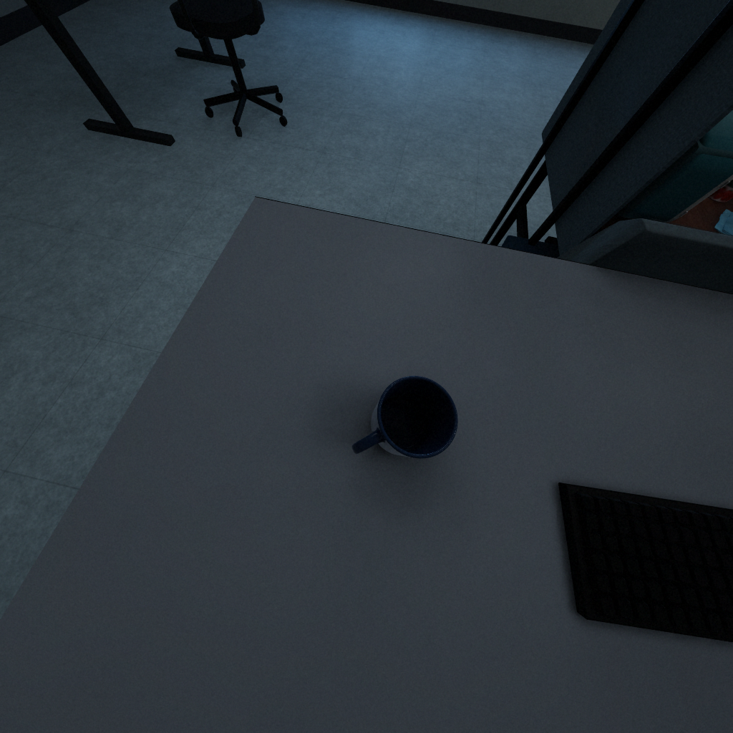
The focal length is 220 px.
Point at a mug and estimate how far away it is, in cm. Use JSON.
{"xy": [419, 424], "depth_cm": 29.8}
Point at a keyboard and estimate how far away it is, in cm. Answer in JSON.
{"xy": [653, 575], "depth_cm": 24.2}
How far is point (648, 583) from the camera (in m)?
0.24
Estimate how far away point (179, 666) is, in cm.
21.3
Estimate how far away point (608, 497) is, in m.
0.27
